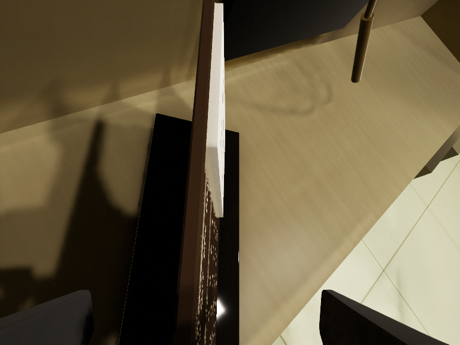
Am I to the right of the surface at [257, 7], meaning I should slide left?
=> No.
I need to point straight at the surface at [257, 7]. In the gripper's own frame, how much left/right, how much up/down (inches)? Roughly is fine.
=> 1 inch right and 6 inches up.
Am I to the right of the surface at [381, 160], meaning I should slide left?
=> No.
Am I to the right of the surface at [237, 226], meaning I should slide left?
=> No.
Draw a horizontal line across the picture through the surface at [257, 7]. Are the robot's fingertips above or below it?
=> The robot's fingertips appear below the surface at [257, 7] in the picture.
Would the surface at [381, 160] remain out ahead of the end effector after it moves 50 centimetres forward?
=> No.
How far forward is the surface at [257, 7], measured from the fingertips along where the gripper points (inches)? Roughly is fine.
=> 6 inches.
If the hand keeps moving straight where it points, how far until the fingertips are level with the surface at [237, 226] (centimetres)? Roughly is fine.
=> 11 centimetres.
